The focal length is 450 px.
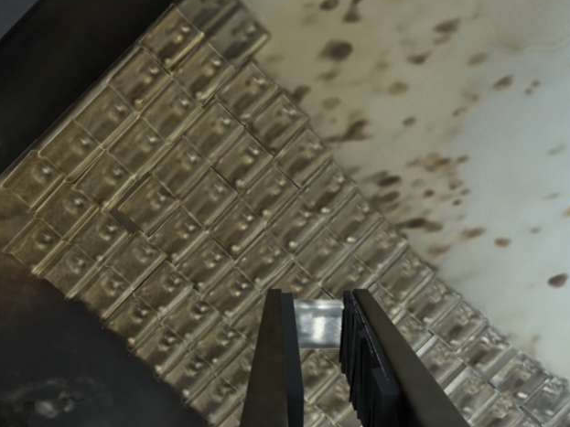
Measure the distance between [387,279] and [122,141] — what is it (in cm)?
9.9

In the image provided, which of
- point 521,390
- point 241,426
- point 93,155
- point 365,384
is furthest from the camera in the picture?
point 521,390

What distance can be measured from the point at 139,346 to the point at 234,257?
0.148 feet

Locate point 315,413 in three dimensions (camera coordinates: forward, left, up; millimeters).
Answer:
(160, -11, -73)

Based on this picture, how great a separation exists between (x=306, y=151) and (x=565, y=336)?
11.6cm

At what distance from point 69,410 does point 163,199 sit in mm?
84

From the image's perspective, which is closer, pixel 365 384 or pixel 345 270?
pixel 365 384

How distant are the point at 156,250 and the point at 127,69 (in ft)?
0.191

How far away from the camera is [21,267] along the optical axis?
5.91 inches

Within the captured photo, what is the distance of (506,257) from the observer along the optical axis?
0.159m

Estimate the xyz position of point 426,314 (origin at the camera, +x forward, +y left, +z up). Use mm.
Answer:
(158, -50, -36)

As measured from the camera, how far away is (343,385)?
0.159m

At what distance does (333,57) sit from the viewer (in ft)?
0.487

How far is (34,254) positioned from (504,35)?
0.170 m

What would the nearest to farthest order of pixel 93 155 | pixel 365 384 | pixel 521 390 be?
pixel 365 384 → pixel 93 155 → pixel 521 390

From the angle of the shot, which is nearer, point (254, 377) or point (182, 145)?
point (254, 377)

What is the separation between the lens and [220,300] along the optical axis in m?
0.154

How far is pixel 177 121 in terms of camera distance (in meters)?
0.146

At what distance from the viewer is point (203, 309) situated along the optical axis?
0.504 ft

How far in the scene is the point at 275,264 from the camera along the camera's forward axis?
15.3cm

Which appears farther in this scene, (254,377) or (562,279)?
(562,279)

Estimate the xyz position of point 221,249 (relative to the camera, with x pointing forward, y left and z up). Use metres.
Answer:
(0.152, 0.021, -0.012)

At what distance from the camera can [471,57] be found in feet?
0.495
